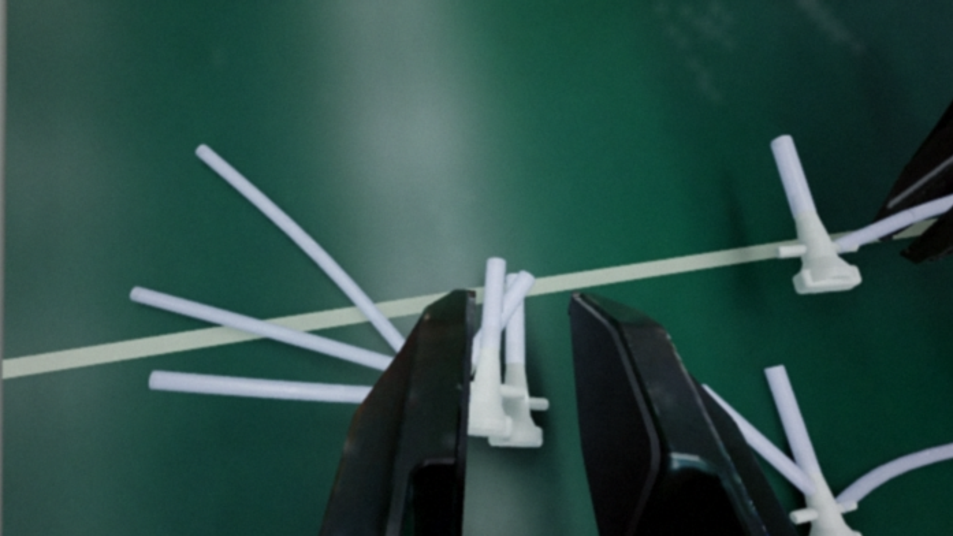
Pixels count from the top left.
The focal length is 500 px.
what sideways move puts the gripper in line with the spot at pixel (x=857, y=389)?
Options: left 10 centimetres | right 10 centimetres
right 10 centimetres
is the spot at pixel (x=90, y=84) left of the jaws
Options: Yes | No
Yes
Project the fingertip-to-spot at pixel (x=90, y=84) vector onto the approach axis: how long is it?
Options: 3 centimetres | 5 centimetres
5 centimetres
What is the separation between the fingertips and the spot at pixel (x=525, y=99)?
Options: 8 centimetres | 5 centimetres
8 centimetres
